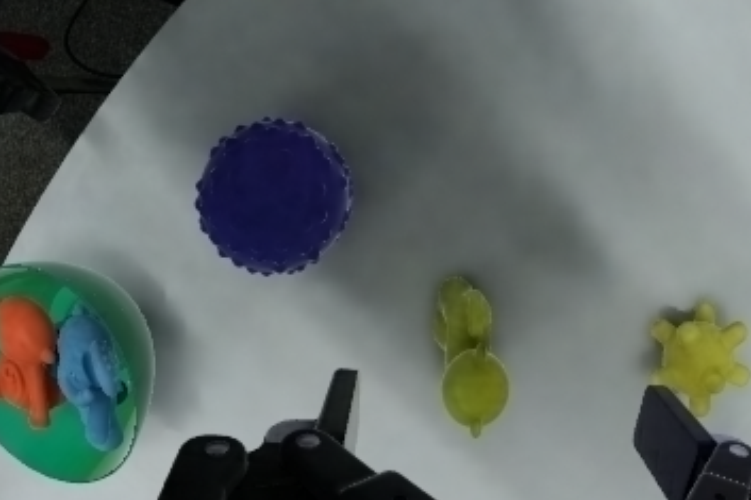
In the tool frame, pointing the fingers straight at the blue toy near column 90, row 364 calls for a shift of 207 millimeters to the left and 40 millimeters down.
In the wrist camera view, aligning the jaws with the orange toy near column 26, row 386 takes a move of 281 millimeters to the left and 68 millimeters down.
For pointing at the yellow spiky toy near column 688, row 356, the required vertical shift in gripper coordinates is down.
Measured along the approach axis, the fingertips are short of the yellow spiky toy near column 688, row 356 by 135 millimeters.
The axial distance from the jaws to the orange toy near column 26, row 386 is 112 millimeters.
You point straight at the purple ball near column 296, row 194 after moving 82 millimeters to the left and 48 millimeters up.
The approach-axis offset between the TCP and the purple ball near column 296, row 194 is 102 millimeters.
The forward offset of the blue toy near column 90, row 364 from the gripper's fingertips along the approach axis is 92 millimeters.
